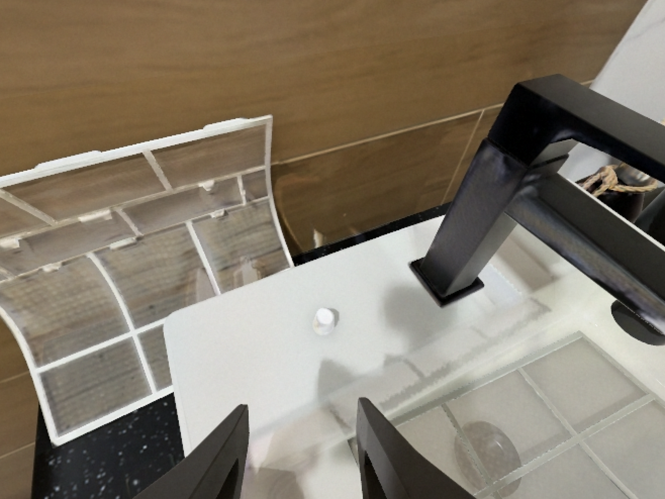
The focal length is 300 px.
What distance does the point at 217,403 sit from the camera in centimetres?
18.1

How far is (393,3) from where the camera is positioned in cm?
24.9

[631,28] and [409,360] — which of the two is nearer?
[409,360]

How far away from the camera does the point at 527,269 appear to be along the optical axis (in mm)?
266

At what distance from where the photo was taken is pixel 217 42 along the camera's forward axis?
0.685 ft

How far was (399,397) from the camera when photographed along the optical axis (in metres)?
0.26

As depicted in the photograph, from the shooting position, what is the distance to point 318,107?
11.12 inches

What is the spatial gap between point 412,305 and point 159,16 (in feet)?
0.84

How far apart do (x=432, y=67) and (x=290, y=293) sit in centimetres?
26.5

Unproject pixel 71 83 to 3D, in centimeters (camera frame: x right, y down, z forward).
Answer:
(-16.8, -10.6, 18.5)

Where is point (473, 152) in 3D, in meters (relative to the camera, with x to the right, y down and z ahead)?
(0.202, -0.141, 0.453)

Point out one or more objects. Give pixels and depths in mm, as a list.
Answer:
- black tap (537, 190): 156 mm
- tap lever (600, 121): 123 mm
- white cap (322, 328): 204 mm

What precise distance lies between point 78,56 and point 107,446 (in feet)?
1.05

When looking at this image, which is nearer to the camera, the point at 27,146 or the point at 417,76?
the point at 27,146

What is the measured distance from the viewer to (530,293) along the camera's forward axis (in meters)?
0.26

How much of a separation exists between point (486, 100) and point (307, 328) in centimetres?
35.9

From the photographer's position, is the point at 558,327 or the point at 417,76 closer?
the point at 417,76

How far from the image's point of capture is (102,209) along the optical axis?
24.1 centimetres
